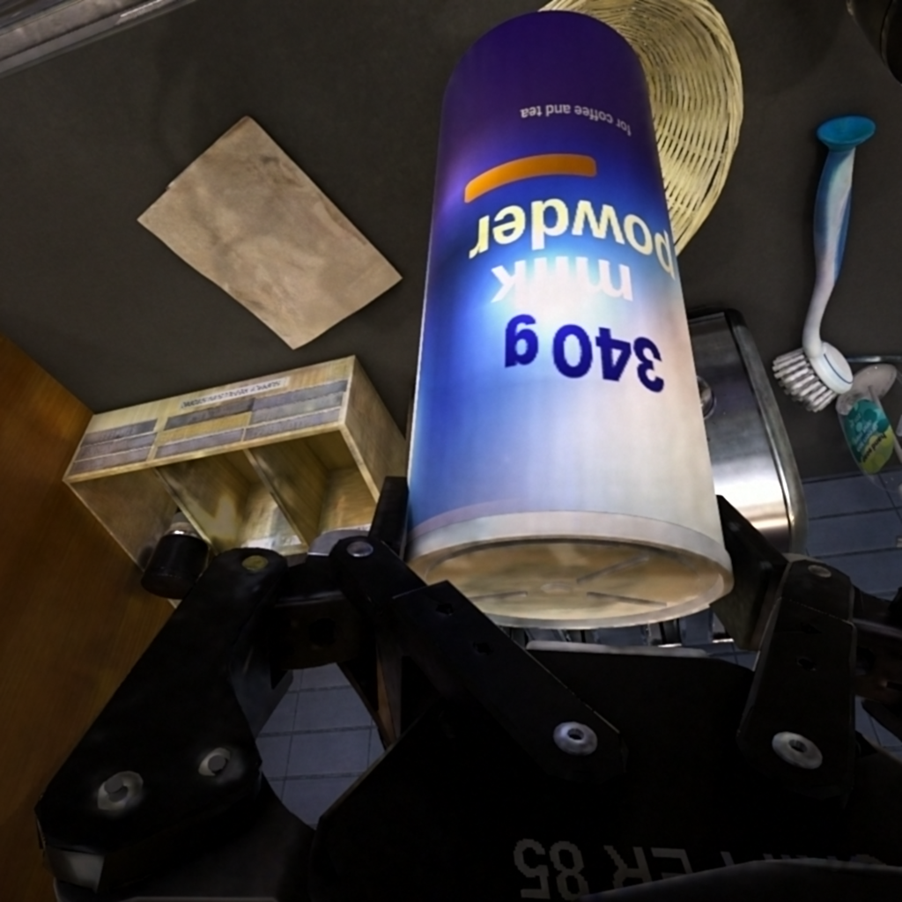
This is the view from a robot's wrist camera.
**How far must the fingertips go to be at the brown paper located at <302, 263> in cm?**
37.8 cm

